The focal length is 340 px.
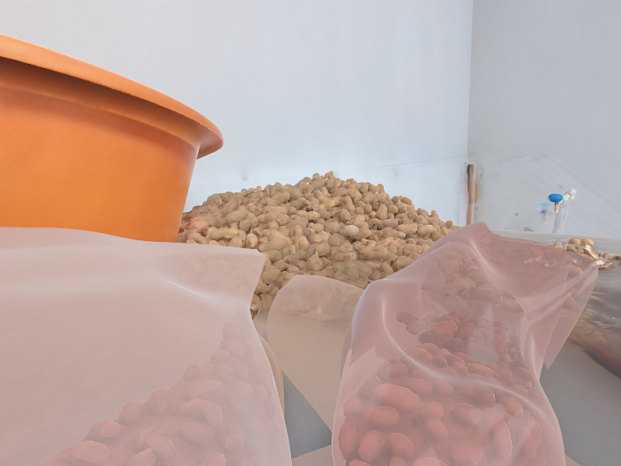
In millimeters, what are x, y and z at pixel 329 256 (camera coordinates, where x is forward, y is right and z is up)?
(431, 24, -30)

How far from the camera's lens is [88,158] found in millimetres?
262

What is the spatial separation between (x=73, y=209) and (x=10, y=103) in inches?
3.09

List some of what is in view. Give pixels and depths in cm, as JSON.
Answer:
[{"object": "peanut", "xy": [370, 254], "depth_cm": 40.1}]

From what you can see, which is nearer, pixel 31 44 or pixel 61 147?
pixel 31 44

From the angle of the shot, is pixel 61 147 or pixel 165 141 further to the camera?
pixel 165 141

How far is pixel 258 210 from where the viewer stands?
53.3cm

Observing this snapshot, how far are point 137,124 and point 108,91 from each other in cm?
3.5

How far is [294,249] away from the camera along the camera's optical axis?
433 millimetres

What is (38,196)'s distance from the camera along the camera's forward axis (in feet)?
0.79

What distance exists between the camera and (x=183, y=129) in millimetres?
355

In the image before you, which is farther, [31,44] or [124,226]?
[124,226]

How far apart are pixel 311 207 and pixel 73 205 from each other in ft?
1.11

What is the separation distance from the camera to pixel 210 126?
35.3 cm

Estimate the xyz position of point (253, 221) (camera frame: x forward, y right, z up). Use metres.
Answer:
(0.480, -0.080, 0.016)

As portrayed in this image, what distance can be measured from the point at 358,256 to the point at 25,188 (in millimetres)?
326

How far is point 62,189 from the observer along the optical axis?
0.25m

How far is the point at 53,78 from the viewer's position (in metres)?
0.23
